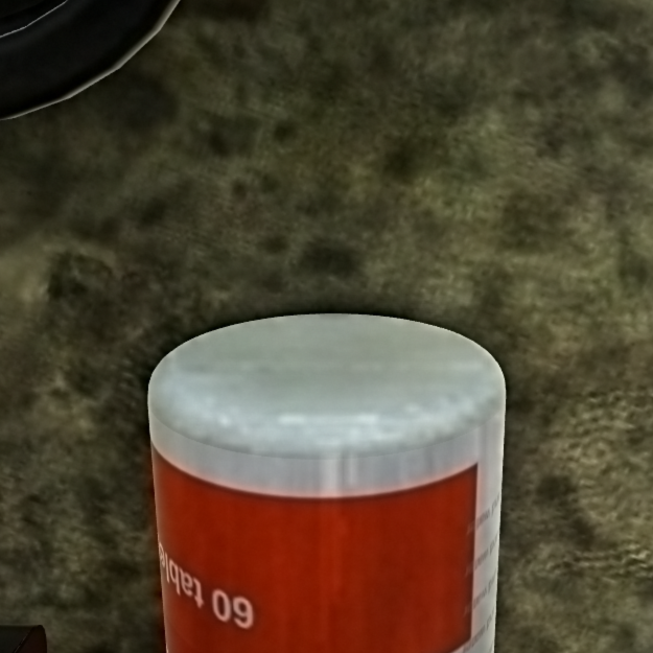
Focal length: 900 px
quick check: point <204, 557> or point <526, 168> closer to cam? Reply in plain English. Point <204, 557>.
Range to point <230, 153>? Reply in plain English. Approximately 14.5 centimetres.
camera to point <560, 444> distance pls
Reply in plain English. Estimated at 15.7 centimetres.
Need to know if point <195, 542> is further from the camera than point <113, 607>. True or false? False.
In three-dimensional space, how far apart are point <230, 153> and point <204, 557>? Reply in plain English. 6.4 centimetres
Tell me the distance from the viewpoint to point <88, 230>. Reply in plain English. I'd estimate 15.0 centimetres.
